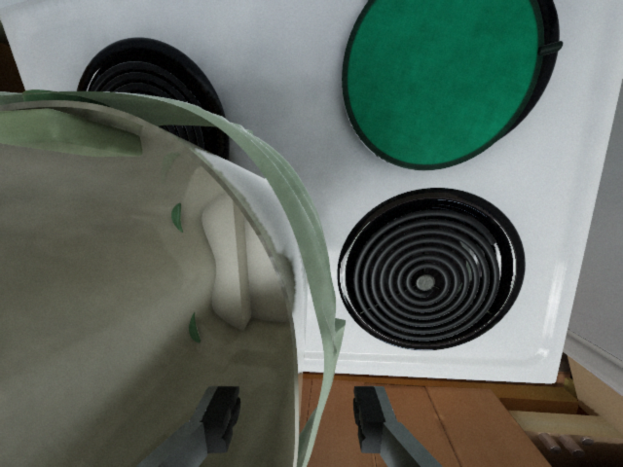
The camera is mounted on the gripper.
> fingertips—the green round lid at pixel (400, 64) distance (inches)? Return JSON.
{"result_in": 11.7}
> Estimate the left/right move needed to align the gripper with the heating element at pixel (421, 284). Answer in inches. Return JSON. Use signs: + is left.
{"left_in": -6.4}
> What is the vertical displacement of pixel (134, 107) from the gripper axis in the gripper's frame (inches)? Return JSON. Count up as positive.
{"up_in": 5.5}
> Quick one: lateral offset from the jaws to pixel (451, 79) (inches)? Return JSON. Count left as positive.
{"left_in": -5.9}
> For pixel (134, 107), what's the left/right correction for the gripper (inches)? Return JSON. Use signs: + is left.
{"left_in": 2.6}
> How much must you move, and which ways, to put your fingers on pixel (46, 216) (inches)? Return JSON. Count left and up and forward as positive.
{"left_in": 6.6, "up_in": 3.5, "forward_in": 1.7}
